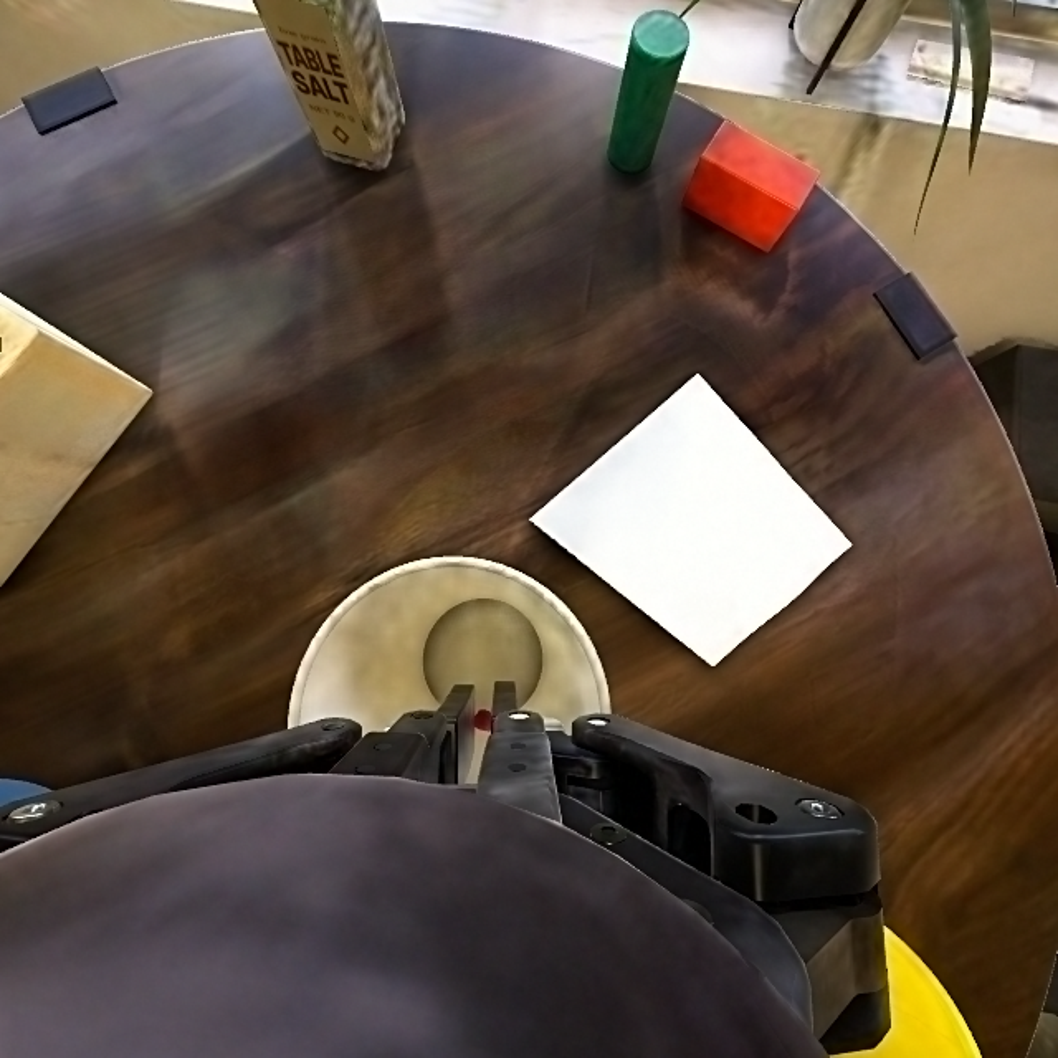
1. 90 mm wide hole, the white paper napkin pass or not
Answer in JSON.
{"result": false}
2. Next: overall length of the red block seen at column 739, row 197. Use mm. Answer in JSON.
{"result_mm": 60}
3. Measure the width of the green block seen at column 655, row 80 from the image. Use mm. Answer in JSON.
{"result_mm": 28}
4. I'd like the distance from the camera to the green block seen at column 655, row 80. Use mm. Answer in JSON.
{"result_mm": 225}
